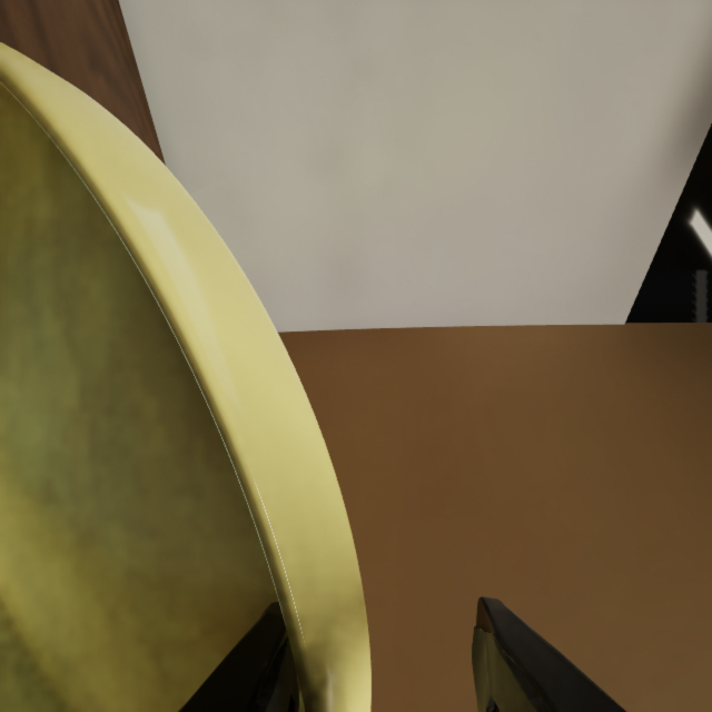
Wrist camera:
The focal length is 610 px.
The scene depth at the surface at <260, 448> is 6.3 centimetres.
The camera sees the surface at <104, 48> at a depth of 34.3 centimetres.
distance from the surface at <484, 688> to the surface at <300, 296> is roughly 46.9 centimetres
Subtracting the depth of the surface at <484, 688> from that of the surface at <300, 296> gives 45.4 centimetres.
The range from the camera to the surface at <515, 156> is 42.9 centimetres.
